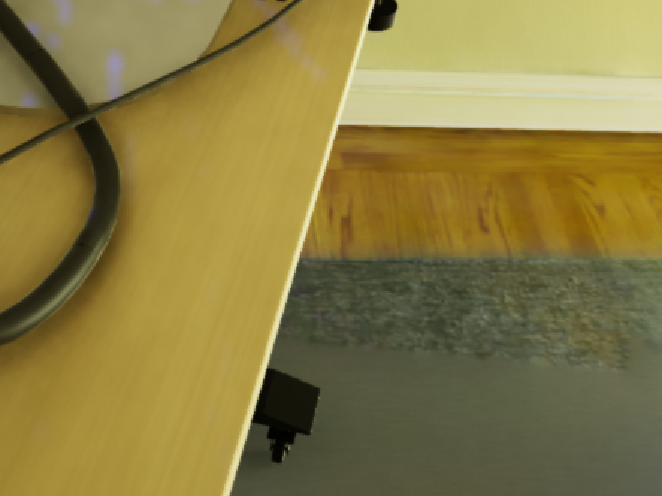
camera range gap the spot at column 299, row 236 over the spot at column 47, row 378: 7 centimeters
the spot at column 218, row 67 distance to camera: 52 centimeters
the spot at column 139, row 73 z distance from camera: 49 centimeters
